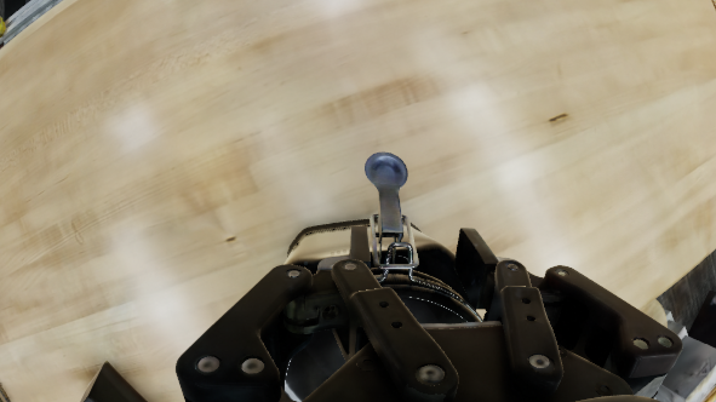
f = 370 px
what is distance of pixel [657, 162] to the camera
Don't use digits.
thirteen inches

Which of pixel [430, 260] and pixel [192, 183] has the smaller distance to the fingertips?
pixel [430, 260]

Sideways adjustment for pixel [657, 162]? Don't use digits.
right by thirteen inches

